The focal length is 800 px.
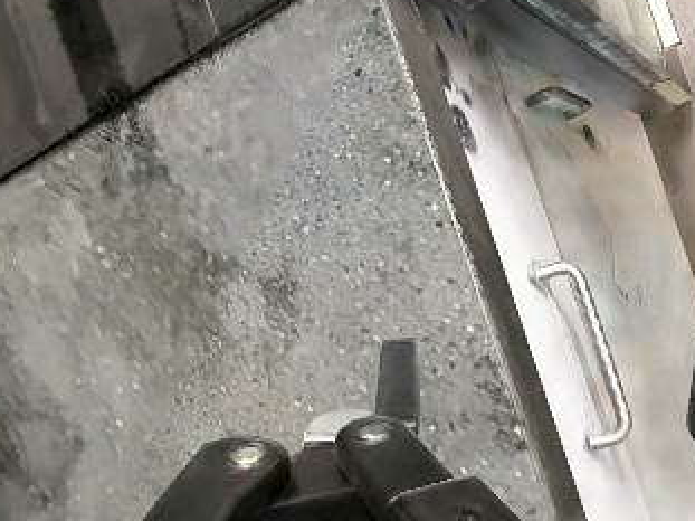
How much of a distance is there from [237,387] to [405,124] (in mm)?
160

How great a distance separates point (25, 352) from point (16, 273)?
4.7 centimetres

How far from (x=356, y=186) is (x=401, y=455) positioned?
26.4 cm

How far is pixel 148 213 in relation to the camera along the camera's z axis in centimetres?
43.6

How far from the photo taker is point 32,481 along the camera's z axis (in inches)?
19.74

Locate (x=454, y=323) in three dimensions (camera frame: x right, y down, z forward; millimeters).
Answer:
(47, 28, 347)

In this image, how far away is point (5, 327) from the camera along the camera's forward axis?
19.80 inches

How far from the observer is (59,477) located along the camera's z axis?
0.488m

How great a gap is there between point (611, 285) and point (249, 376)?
34.9cm

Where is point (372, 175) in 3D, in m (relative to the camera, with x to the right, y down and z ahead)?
(0.012, -0.038, 0.364)

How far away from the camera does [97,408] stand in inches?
18.38

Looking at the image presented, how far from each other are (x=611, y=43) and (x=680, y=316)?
0.313 metres

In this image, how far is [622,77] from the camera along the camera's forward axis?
0.807m

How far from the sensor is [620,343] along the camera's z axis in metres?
0.603

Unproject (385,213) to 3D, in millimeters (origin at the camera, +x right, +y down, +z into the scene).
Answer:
(18, -21, 362)

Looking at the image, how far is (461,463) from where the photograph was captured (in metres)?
0.349

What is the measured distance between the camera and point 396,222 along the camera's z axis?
35.9 cm

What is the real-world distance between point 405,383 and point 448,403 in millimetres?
217
